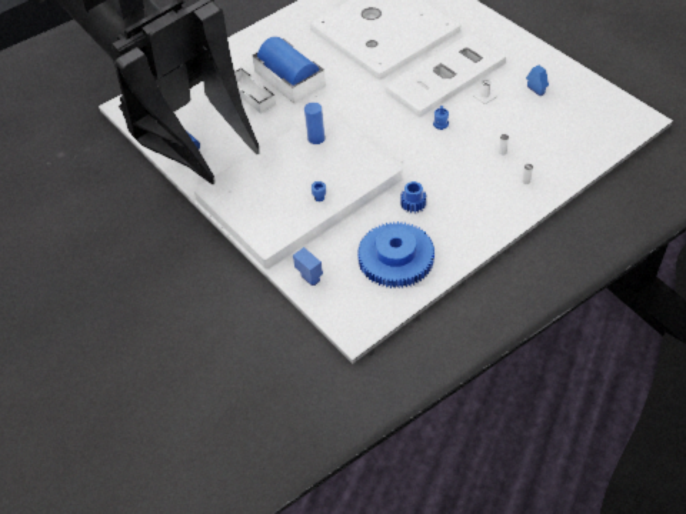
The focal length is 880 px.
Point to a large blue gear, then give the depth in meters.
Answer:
(388, 261), 0.698 meters

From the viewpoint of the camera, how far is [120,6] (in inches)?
26.80

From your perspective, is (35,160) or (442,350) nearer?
(442,350)

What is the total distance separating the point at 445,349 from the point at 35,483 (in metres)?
0.312

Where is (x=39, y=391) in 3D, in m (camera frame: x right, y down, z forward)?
(-0.230, 0.102, 0.666)

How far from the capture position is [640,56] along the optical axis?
0.866m

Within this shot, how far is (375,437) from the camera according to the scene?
62.7 centimetres

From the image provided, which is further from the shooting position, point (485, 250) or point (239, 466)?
point (485, 250)

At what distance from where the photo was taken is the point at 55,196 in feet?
2.597

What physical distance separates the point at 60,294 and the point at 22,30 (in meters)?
0.422

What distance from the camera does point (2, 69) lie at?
90.7 cm

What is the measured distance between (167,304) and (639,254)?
15.21 inches

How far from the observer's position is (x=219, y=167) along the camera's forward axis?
2.604 ft

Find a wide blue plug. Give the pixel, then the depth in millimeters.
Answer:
(303, 264), 686 millimeters

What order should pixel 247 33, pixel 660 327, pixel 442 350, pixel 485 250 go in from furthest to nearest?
pixel 660 327 > pixel 247 33 > pixel 485 250 > pixel 442 350

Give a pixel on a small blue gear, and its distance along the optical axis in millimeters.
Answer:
[413,192], 750 millimeters

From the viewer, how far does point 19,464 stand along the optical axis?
63.0cm

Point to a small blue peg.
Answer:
(538, 77)

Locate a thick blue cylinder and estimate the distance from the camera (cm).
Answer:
(269,52), 84.5 cm

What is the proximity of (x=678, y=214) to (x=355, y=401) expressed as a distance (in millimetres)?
323

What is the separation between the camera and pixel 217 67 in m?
0.698

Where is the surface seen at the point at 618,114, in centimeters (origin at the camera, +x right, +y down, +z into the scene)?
(25.5, -13.2, 80.8)
